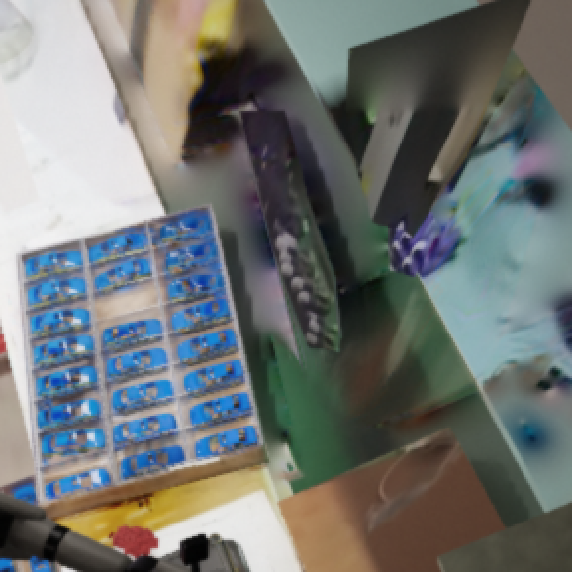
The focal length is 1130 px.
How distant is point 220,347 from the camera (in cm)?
240.5

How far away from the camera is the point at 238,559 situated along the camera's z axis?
6.844ft

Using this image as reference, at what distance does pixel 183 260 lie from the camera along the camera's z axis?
2570 mm

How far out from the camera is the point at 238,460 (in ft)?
7.22

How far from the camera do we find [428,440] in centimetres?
212.3

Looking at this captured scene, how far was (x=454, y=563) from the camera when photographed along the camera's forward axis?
164.3 centimetres

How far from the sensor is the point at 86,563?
6.226 ft
